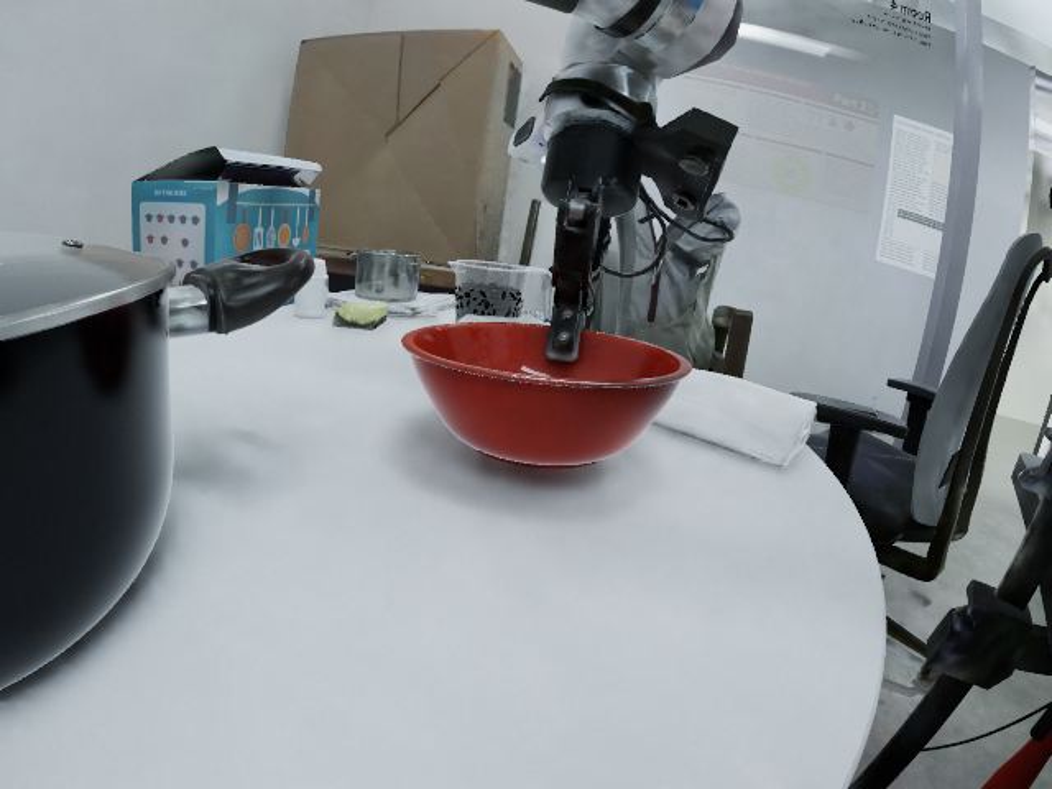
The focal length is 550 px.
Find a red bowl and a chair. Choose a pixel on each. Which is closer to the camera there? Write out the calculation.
Red bowl: pixel (466, 370), depth ≈ 23.7 cm
Chair: pixel (725, 324), depth ≈ 105.3 cm
Depths: 23.7 < 105.3
Answer: red bowl
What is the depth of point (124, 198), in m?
0.795
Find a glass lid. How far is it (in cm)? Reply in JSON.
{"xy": [33, 278], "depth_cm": 10.2}
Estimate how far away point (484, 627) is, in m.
0.182
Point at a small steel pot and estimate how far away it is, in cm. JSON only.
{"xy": [375, 281], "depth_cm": 70.8}
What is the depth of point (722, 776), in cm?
12.4
